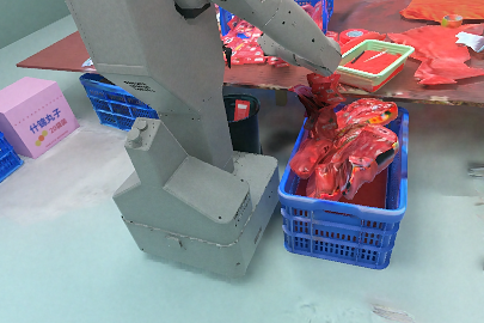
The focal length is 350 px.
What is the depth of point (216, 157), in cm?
126.7
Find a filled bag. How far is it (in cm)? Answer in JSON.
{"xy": [373, 146], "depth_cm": 121.0}
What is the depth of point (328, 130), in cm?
135.1
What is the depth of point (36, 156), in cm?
214.4
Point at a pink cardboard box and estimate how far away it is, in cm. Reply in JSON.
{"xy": [32, 116], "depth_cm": 206.8}
